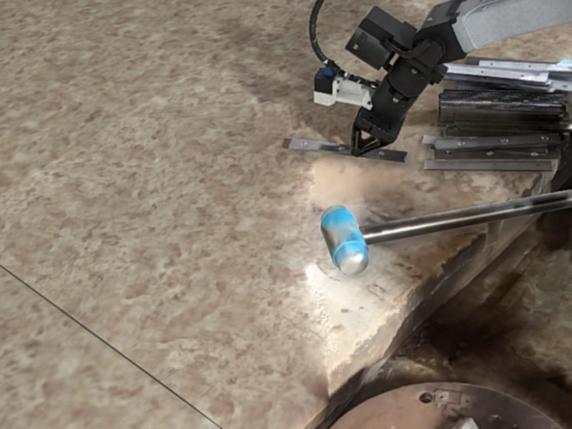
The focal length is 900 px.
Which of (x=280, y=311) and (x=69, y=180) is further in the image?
(x=69, y=180)

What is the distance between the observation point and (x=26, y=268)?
4.242 ft

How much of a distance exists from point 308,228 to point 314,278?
0.10m

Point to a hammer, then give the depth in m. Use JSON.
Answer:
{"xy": [344, 228], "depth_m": 1.208}

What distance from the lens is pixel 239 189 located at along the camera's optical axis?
137.7 cm

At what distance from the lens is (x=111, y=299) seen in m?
1.23

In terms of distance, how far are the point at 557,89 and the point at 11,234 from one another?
2.902 ft

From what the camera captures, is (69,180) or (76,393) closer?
(76,393)

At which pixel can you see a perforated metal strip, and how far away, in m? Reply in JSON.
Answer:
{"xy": [328, 145], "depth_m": 1.413}

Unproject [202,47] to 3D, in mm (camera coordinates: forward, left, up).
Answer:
(1711, 159, 317)

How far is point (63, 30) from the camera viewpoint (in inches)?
71.80

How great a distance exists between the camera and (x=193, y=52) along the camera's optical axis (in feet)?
5.58

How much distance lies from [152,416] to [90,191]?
0.46 m

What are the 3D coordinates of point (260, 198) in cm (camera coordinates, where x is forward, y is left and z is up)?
(135.4, 3.8, 2.4)

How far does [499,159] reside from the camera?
1362 millimetres

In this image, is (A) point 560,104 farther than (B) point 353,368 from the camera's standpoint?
Yes

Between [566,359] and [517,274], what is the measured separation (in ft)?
0.55

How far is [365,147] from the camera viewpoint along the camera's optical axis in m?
1.37

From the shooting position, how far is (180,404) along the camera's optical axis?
3.540 feet
